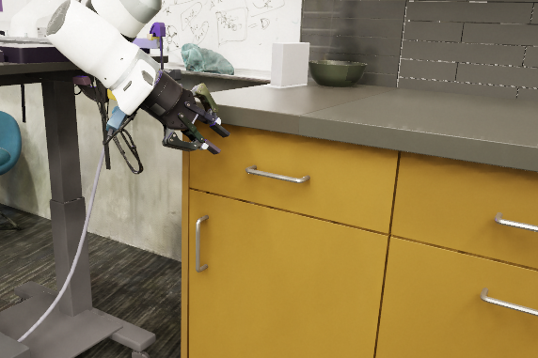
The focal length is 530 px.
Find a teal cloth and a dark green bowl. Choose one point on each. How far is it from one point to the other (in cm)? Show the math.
Teal cloth: pixel (197, 57), depth ≈ 189.7 cm
Dark green bowl: pixel (320, 70), depth ≈ 141.0 cm
Gap in the image plane ≈ 40.4 cm
Depth gap = 189.7 - 141.0 = 48.7 cm
Distance = √(gap in the image plane² + depth gap²) = √(40.4² + 48.7²) = 63.3 cm
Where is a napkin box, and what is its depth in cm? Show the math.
Position in the image: (287, 67)
Opposite edges: (285, 88), (288, 42)
Apparent size = √((288 - 285)² + (88 - 42)²) = 46 px
Actual size ≈ 11.5 cm
Distance = focal length · actual size / apparent size = 530 · 11.5 / 46 = 132.5 cm
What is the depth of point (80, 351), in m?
1.444
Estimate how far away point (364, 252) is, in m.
0.994
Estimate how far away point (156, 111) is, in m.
0.914
